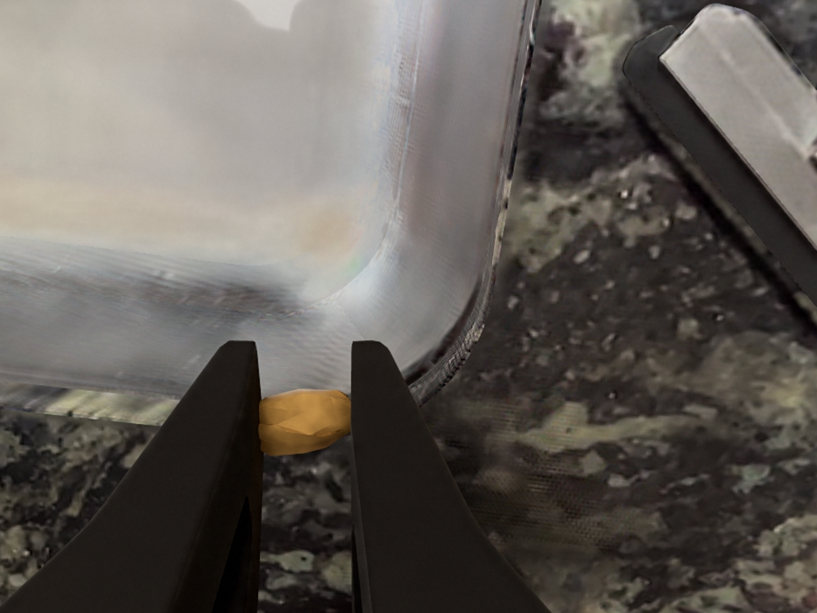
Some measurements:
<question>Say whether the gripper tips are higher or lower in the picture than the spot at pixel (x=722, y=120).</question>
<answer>lower</answer>
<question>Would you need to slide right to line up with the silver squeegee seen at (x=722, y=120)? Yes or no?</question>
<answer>yes</answer>
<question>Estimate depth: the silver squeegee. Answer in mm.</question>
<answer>320 millimeters</answer>
